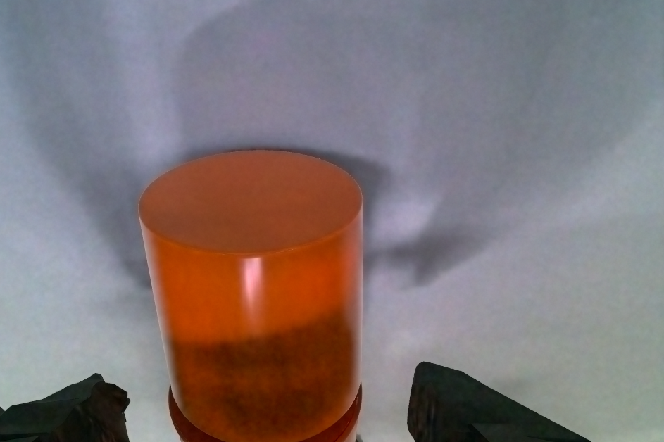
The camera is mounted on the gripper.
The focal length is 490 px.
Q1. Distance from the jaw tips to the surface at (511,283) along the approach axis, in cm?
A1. Roughly 1.7cm.

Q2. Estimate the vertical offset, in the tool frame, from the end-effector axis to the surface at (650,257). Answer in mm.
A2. Shift 27mm up.

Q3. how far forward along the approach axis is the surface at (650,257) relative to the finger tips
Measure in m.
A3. Looks like 0.014m.

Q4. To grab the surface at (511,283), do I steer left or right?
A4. Right for the surface at (511,283).

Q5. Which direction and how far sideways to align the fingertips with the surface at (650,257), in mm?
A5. Close to 86mm to the right.

